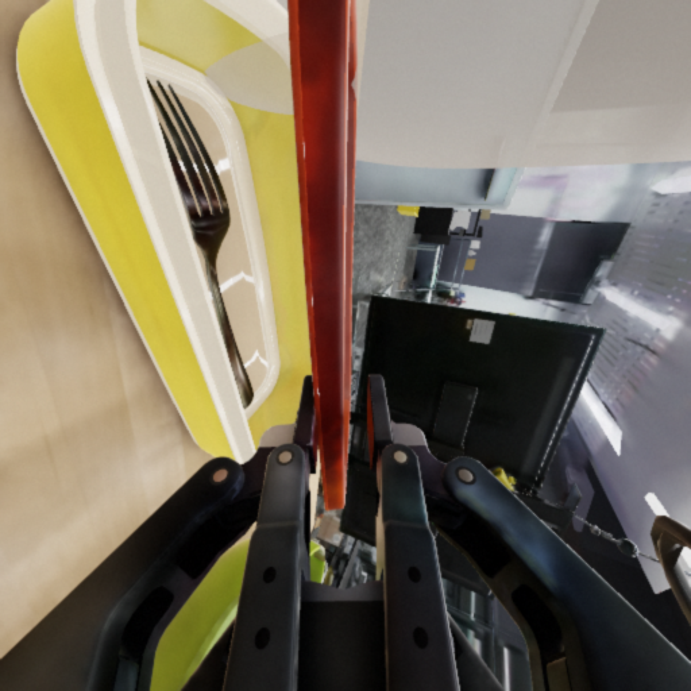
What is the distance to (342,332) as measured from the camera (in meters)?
0.082

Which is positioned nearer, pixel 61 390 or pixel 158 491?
pixel 61 390

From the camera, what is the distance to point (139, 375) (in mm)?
141

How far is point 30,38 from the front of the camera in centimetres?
7.3

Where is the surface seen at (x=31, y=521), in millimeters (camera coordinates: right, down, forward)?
(-138, 77, 112)

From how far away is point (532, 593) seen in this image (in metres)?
0.069

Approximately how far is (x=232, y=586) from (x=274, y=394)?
0.461 ft

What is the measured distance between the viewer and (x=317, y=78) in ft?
0.169

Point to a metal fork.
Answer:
[205, 236]

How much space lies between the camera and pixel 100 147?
0.076m

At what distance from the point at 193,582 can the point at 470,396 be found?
120.5cm

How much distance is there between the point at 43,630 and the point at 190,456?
150 mm

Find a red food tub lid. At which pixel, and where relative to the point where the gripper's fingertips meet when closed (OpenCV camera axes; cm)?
[317, 170], offset (-0.6, -6.3, -6.7)

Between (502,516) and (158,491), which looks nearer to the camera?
(502,516)

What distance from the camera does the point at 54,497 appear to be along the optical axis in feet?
0.387

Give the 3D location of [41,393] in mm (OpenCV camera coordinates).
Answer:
(-126, 20, 106)

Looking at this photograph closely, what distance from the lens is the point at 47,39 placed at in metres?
0.069

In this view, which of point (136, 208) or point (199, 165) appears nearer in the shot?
point (136, 208)

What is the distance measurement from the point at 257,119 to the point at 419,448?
7.70 inches
